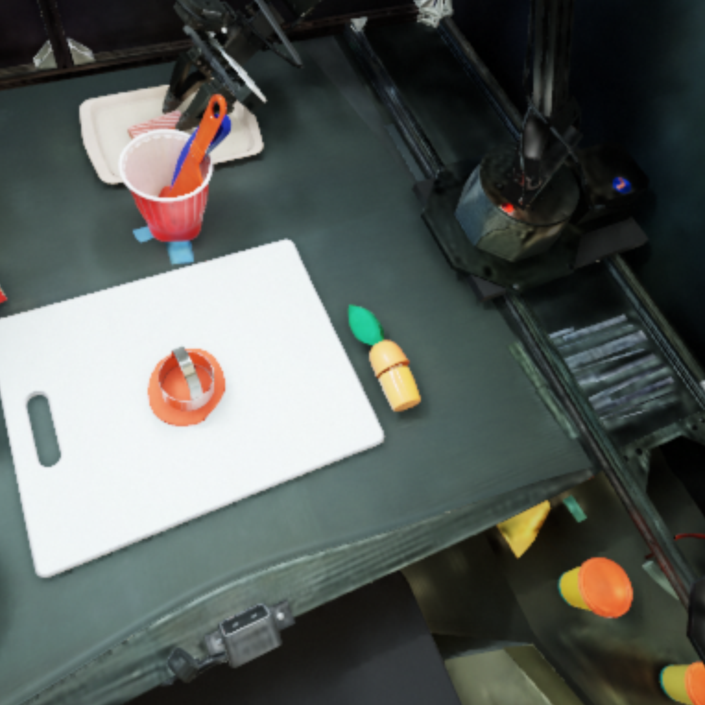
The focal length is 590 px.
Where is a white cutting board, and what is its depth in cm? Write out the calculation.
Location: (165, 469)
Endpoints: (13, 452), (331, 324)
Span in the image = √((331 - 13)² + (452 - 324)²) = 343 px
Actual span ≈ 36.1 cm
Distance = focal length · actual span / span in the image = 590 · 36.1 / 343 = 62.1 cm
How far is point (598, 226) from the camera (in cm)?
78.0
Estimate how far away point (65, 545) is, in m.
0.550
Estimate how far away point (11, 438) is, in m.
0.587
